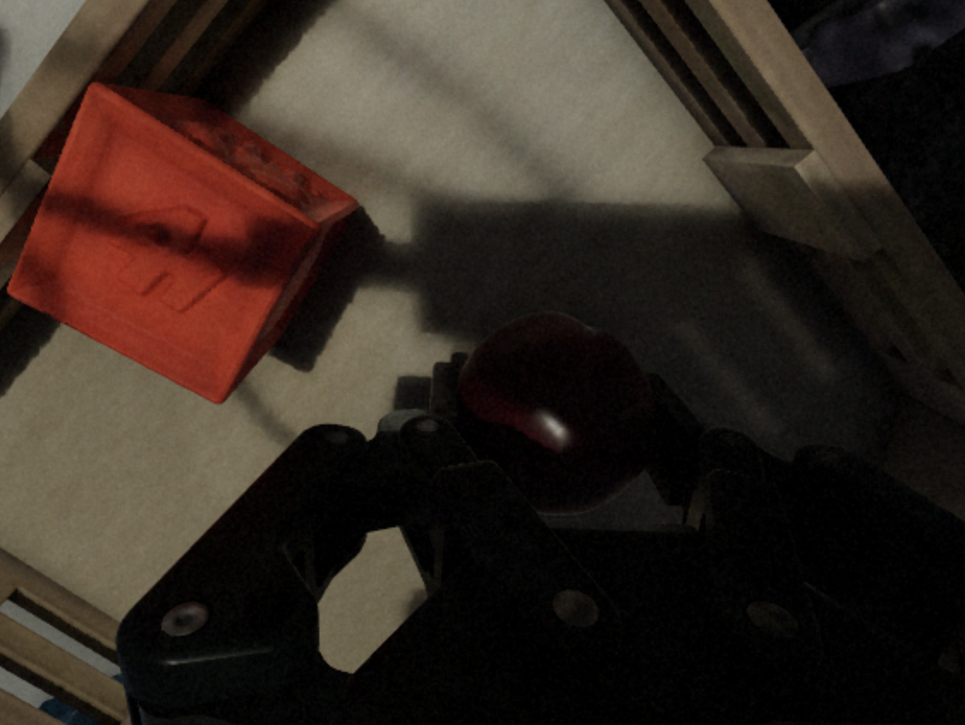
(1) Please tell me the depth of the orange toy block at (150, 203) as seen from the camera. Use millimetres.
Solution: The camera depth at the orange toy block at (150, 203) is 123 mm.
(2) How wide is the orange toy block at (150, 203) from the gripper's point of view in millimetres?
Solution: The orange toy block at (150, 203) is roughly 72 mm across.
